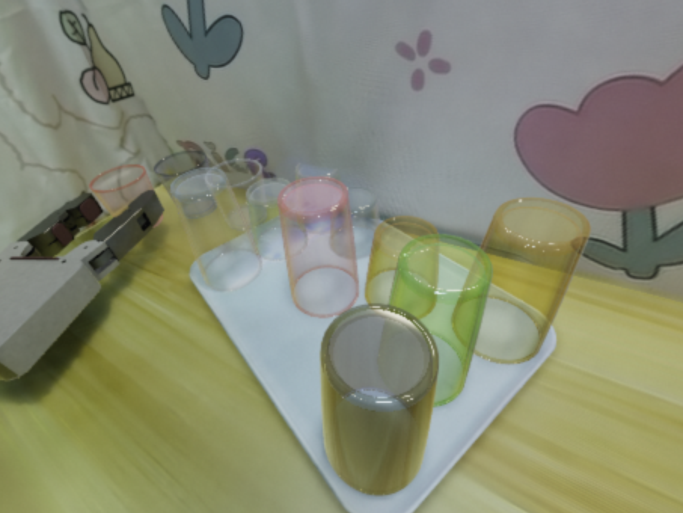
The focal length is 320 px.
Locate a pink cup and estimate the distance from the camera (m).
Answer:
[320,236], 0.288 m

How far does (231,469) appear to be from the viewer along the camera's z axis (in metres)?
0.255

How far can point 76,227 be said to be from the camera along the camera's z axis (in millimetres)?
450

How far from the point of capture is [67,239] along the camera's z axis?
423 mm

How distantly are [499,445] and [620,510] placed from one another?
0.077m

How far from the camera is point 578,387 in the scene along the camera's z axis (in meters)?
0.304

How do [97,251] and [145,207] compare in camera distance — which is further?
[145,207]

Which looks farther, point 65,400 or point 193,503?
point 65,400

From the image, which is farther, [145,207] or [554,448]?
[145,207]

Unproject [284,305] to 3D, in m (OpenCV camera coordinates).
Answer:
(-0.074, 0.059, 0.376)

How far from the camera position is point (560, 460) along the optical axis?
10.28 inches

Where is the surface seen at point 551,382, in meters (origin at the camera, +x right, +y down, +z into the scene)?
(0.184, 0.115, 0.307)

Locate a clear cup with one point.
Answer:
(234, 254)

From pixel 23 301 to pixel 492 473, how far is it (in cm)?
45.2

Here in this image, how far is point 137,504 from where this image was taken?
0.779 feet

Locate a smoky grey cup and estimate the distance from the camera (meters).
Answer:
(379, 393), 0.159 meters

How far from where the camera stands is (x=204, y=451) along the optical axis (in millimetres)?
265

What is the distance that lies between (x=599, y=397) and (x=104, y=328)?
519 mm

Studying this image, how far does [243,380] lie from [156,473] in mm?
100

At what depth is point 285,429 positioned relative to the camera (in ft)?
0.914
